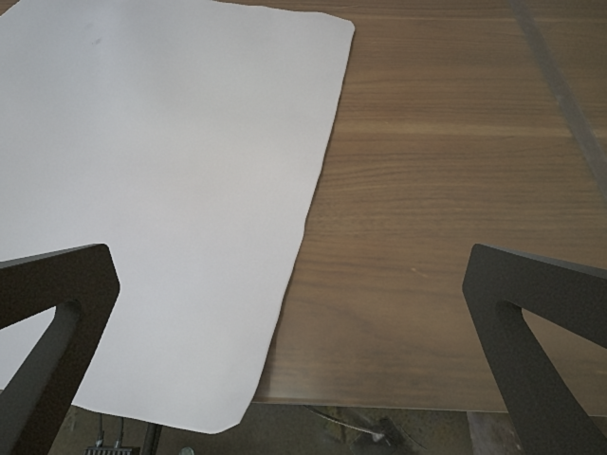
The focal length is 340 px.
Given the gripper's current pointing direction, how far ahead of the fingertips is point 147,170? Reply in plain English. Point 147,170 is 19.1 centimeters ahead.
Quick one: depth of point 455,383? Reply in plain English. 20.2 centimeters.
By how much, and which way, is point 147,170 off to the side of the gripper? Reply in plain English. Roughly 12.2 centimeters to the left for point 147,170.
How much approach distance remains between the fingertips and point 471,117? Reply in plain English. 24.8 centimeters.
Which way, up or down in its own camera frame, should the end effector shift to point directly at point 455,383? Reply in plain English. Direction: down.
